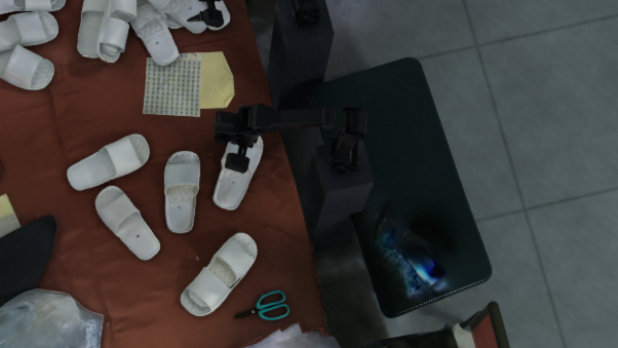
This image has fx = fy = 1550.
Q1. Which lies at a shorter distance from the camera: point x=586, y=227 or the white slipper at x=179, y=208? Tell me briefly.
A1. That's the white slipper at x=179, y=208.

Q2. Find the depth of point x=267, y=60. Tell me briefly.
A2. 17 ft, roughly.

Q3. How far would I have to move to get from the white slipper at x=179, y=208 to point x=586, y=227 in a straight line? Tell me briefly.
A3. Around 5 ft.

Q4. Quick one: depth of the size label sheet at x=166, y=82? Tell me briefly.
A4. The depth is 15 ft.

Q5. Can you tell how far the pale yellow sheet at x=217, y=80 is from the camera? Tell me briefly.
A5. About 15 ft.

Q6. I'm trying to tell which is farther from the camera, point x=483, y=313 or point x=348, y=285. Tell me briefly.
A6. The more distant is point x=348, y=285.

Q7. Let me check the distance from point x=233, y=273 to the size label sheet at x=166, y=82. Tell me briefly.
A7. It's about 2 ft.

